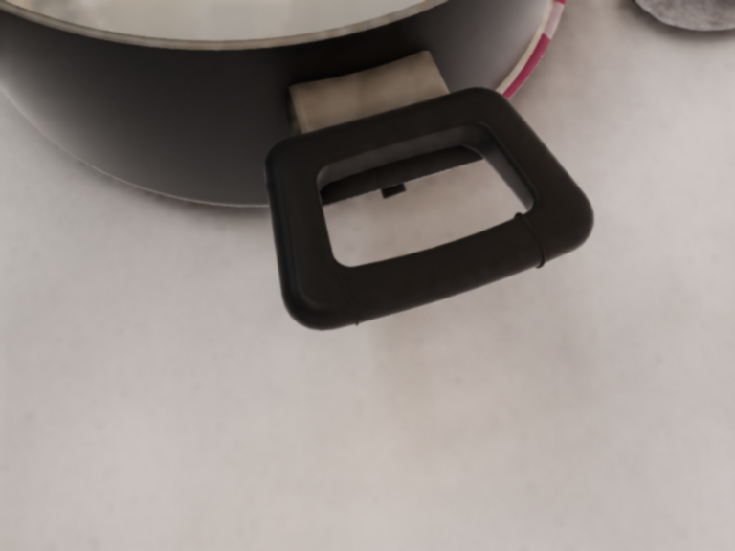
Operator: Distance from the black pot seen at column 302, row 154 to the point at column 32, row 61 (centimeters)? Digits only.
Robot: 8
Operator: Which is more close to camera, the point at column 32, row 61 or the point at column 533, row 81?
Robot: point at column 32, row 61
Operator: quick q: the black pot seen at column 302, row 154 under 8.1 centimeters from the cam? Reply YES or NO.
Robot: NO.
Operator: Find the distance between the point at column 93, row 172 and the camera. (in centimeters) Digits only.
Robot: 27
Operator: does the camera sit more than 20 centimeters from the point at column 23, row 168
Reply YES or NO.
Robot: YES.
Operator: What's the z-distance of the point at column 525, row 46 from the camera (centimeters)? Digits only.
Robot: 26
